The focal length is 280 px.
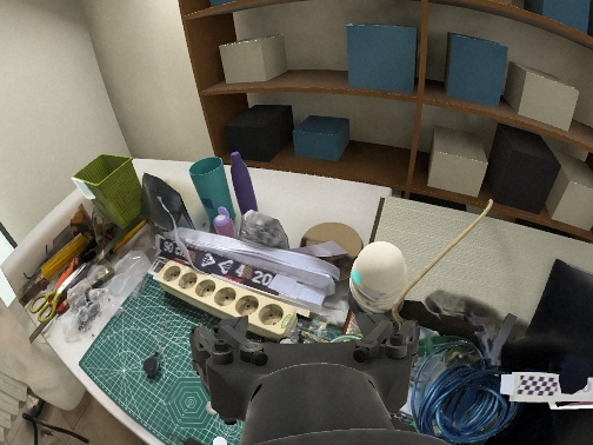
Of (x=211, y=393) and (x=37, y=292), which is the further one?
(x=37, y=292)

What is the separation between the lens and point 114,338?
437 millimetres

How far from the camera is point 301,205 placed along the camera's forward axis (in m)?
0.684

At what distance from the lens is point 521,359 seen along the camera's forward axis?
27.1 cm

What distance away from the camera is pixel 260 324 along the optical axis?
406 mm

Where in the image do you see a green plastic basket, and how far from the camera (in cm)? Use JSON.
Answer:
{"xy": [97, 179], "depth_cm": 70.4}

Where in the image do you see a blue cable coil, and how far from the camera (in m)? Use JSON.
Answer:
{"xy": [448, 403], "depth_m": 0.256}

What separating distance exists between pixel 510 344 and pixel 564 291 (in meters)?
0.177

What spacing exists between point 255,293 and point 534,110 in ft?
3.785

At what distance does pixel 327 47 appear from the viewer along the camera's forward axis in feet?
3.971

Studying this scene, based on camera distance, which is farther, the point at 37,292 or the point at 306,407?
the point at 37,292

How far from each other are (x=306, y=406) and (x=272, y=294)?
415mm

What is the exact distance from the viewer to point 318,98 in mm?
1424

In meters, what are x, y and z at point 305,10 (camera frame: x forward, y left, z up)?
(1.109, -0.041, 1.051)

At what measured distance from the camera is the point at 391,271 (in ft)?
1.110

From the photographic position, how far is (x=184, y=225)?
58.9cm

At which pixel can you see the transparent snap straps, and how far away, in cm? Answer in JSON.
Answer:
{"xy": [299, 324], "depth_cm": 40.4}

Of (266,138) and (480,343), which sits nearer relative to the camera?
(480,343)

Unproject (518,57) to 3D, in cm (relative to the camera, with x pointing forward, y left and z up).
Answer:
(82.1, -98.7, 75.7)

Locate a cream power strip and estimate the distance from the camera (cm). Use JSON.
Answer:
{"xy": [202, 294], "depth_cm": 47.7}

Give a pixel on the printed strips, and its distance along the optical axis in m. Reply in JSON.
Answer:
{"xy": [304, 291], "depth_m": 0.451}

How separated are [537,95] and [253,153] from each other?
132.2 cm
